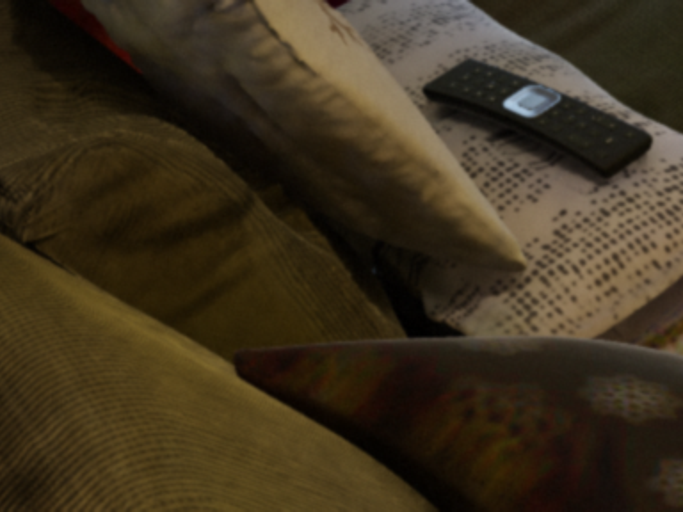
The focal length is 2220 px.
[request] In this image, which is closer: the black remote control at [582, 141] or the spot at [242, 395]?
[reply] The spot at [242, 395] sits closer.
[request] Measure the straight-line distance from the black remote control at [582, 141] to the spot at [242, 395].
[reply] Roughly 0.52 metres.
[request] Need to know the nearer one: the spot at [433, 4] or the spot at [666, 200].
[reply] The spot at [666, 200] is closest.
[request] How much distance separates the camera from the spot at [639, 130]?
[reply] About 1.57 metres.
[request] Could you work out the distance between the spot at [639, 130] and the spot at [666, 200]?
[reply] Estimated: 0.06 metres.
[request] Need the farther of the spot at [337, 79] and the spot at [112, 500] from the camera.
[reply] The spot at [337, 79] is more distant.
